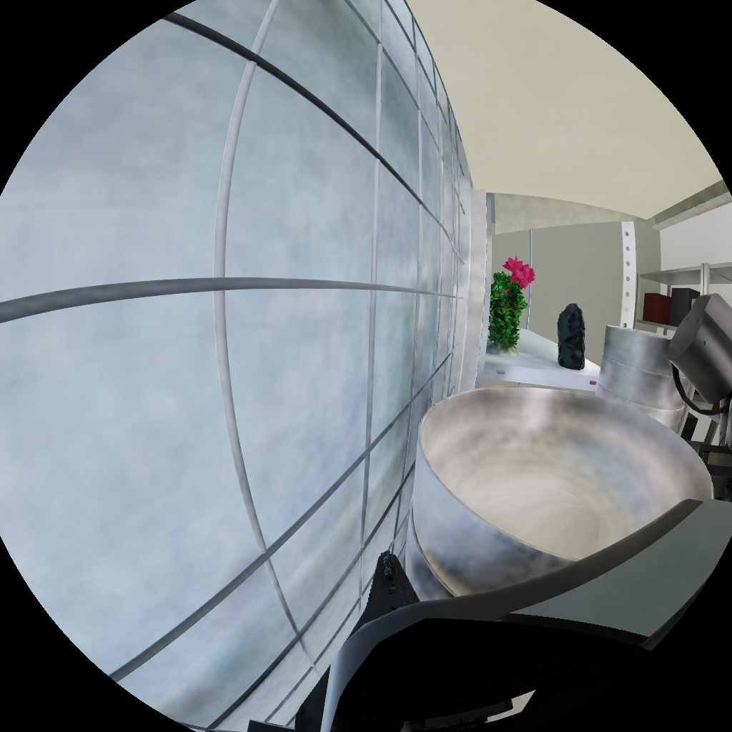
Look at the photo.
Input: Tell me the distance between point (654,389) and the green plastic plant at (502,313).
A. 6.3 in
B. 12.7 in
Output: B
Input: Is the gap between the camera and the dark rock ornament at (575,347) smaller than 7 in?
A. Yes
B. No
Output: B
Input: How far is the dark rock ornament at (575,347) to point (495,645)?
A. 5.3 in
B. 20.0 in
C. 10.3 in
D. 39.0 in
Output: B
Input: Distance from camera: which is greater, the green plastic plant at (502,313) or point (495,645)?
A. point (495,645)
B. the green plastic plant at (502,313)
Output: B
Input: Can you tell how far point (545,515) is from the camera?
A. 1.5 in
B. 0.9 in
C. 2.5 in
D. 4.0 in
Output: D
